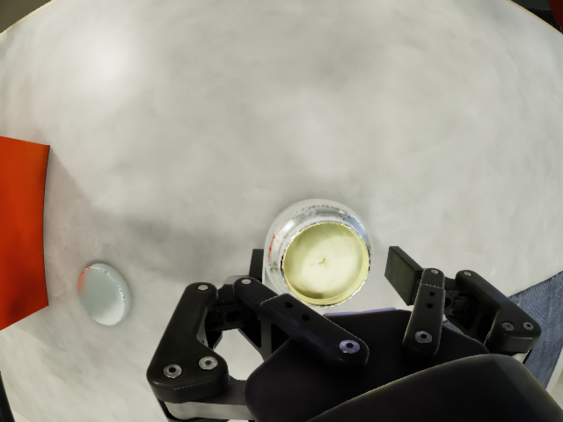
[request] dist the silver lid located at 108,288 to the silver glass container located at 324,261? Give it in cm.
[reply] The segment joining the silver lid located at 108,288 and the silver glass container located at 324,261 has a length of 20.1cm.
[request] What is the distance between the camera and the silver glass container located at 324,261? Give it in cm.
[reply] The silver glass container located at 324,261 has a depth from the camera of 17.3cm.
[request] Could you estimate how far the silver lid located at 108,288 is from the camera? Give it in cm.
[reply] The distance from the camera to the silver lid located at 108,288 is 20.9cm.
